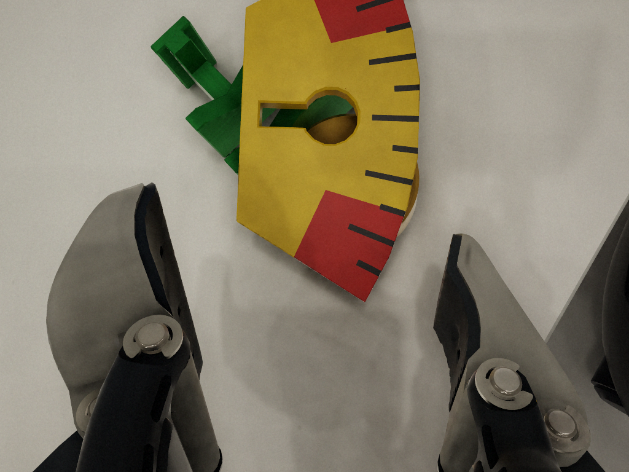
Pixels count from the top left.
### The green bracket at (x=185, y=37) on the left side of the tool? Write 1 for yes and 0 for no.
1

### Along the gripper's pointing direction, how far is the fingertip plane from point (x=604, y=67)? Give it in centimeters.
5.8 centimeters

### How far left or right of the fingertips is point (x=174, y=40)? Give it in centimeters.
left 4.7 centimeters

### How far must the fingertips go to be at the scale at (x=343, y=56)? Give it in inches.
1.9 inches

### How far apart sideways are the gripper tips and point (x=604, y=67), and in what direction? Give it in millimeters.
right 83 millimeters

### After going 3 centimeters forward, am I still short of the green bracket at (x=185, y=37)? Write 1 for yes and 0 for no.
1

